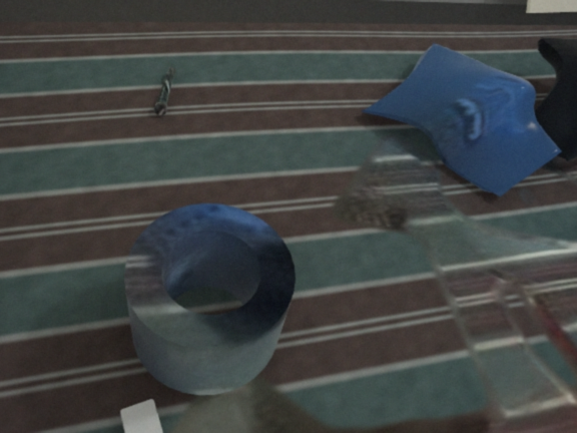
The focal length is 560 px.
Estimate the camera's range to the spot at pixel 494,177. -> Close to 333 mm.
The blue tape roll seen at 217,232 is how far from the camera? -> Around 236 mm.
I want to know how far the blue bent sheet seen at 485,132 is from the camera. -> About 340 mm from the camera.
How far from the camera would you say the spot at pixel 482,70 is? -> Roughly 362 mm from the viewpoint.
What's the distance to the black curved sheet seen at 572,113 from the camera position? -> 348 mm or so.
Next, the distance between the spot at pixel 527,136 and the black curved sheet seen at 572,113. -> Roughly 36 mm.
